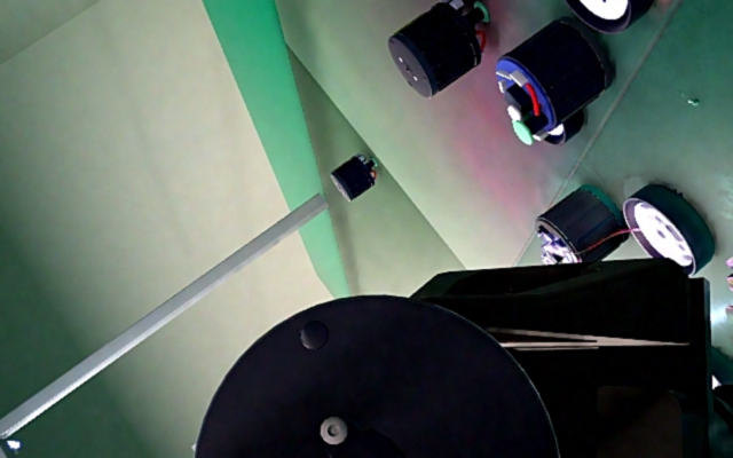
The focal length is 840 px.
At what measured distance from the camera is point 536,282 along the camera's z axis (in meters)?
0.217

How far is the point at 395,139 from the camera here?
112.7 centimetres

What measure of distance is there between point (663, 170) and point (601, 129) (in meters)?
0.058

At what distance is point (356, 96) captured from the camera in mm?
1168

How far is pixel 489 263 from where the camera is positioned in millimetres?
1111

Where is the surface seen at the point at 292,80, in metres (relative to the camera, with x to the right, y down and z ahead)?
(-0.133, -0.267, 1.519)

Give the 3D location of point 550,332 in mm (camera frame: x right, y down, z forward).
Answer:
(37, 21, 170)

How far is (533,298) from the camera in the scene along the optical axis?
0.552 ft

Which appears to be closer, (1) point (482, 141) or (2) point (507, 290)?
(2) point (507, 290)

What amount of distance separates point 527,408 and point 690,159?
1.405ft

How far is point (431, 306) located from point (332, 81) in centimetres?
113.4

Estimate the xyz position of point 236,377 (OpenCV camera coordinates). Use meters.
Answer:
(-0.020, 0.023, 0.130)

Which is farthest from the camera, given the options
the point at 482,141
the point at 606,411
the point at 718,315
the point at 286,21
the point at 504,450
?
the point at 286,21

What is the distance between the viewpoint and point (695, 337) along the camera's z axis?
0.217 metres

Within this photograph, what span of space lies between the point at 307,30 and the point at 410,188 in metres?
0.269

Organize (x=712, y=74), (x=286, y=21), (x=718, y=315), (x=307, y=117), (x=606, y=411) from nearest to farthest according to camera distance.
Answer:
(x=606, y=411)
(x=712, y=74)
(x=718, y=315)
(x=286, y=21)
(x=307, y=117)

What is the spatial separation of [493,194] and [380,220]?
74.9 centimetres

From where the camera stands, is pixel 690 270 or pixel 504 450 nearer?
pixel 504 450

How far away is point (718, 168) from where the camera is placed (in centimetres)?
49.2

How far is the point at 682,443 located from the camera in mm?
192

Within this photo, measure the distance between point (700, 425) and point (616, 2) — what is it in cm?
29.6

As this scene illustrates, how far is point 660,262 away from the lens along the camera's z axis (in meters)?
0.193

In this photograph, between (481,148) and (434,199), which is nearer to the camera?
(481,148)
